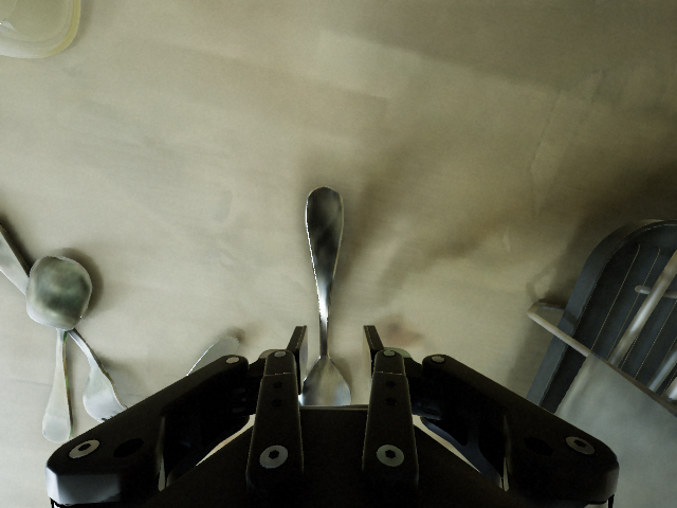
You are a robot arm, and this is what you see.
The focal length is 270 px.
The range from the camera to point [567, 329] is 0.156 metres.
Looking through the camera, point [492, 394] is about 0.087 metres away.
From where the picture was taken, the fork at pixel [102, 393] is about 0.186 metres away.
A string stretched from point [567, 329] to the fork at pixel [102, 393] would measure 0.303 metres.
